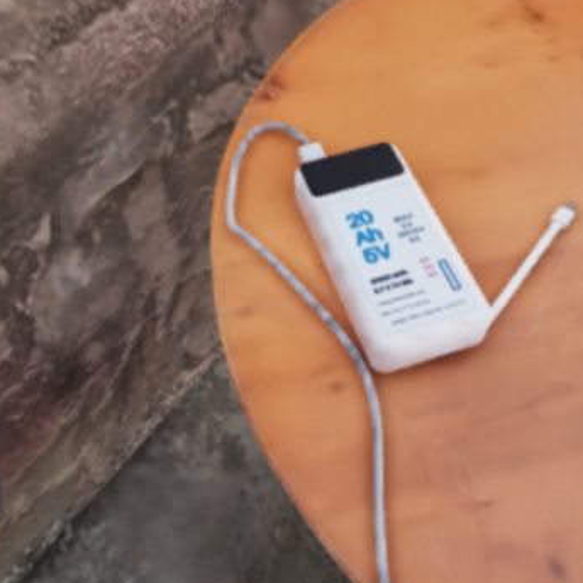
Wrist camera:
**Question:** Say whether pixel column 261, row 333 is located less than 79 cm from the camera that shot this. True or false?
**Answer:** true

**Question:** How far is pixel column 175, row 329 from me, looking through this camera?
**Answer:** Depth: 92.3 cm.

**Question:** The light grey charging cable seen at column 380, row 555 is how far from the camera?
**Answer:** Its depth is about 32.5 cm.

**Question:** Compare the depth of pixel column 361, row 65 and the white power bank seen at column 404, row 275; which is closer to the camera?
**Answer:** The white power bank seen at column 404, row 275.

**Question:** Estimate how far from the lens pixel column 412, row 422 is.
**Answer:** Estimated at 37.0 cm.

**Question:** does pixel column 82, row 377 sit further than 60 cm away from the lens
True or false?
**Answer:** true

